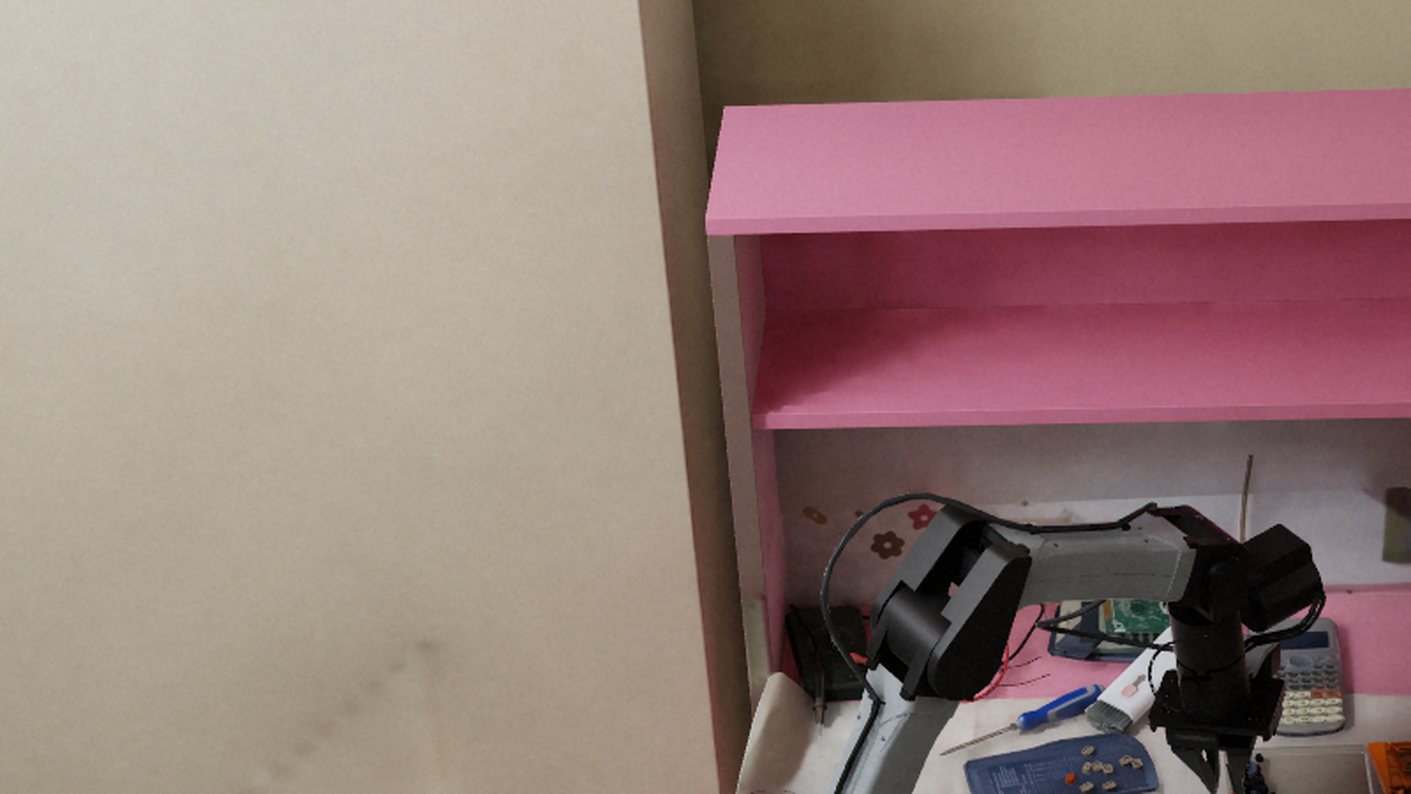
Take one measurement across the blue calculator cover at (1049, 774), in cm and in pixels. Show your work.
True size ~ 16.3 cm
Edge pixels: (968, 787), (1151, 758)
Apparent size = sqrt((1151 - 968)**2 + (787 - 758)**2) = 185 px
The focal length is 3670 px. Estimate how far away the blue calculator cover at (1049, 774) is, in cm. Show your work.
Distance from the camera = focal length * true size / apparent size = 3670 * 16.3 / 185 = 323.4 cm
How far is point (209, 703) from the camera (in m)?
3.63
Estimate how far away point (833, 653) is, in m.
3.33
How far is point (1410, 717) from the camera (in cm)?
323.6
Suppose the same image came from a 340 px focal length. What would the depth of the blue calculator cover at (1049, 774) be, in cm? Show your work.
Distance from the camera = focal length * true size / apparent size = 340 * 16.3 / 185 = 30.0 cm
